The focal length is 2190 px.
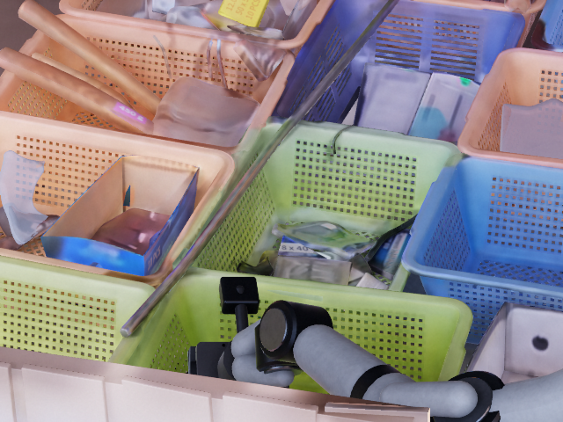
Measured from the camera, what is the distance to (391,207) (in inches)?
113.68

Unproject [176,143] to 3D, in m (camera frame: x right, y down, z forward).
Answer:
(-0.136, -0.087, 2.834)

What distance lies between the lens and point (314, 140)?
2890 millimetres

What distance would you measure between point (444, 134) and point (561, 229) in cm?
30.6

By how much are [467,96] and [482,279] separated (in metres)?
0.60

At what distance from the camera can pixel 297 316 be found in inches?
90.44

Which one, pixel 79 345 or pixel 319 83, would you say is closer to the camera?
pixel 79 345

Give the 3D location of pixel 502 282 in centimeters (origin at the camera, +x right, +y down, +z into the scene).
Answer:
(25.9, 8.4, 256.8)

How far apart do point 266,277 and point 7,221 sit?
0.43 meters

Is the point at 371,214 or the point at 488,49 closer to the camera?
the point at 371,214

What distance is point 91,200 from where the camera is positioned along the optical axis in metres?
2.79

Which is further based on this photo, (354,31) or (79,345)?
(354,31)

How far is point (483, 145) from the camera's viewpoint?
2.89 m

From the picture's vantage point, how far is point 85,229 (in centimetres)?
277.8

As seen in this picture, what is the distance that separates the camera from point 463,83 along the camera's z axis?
10.329 ft

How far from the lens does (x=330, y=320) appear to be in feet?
7.63

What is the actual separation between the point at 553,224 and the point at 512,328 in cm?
24.2
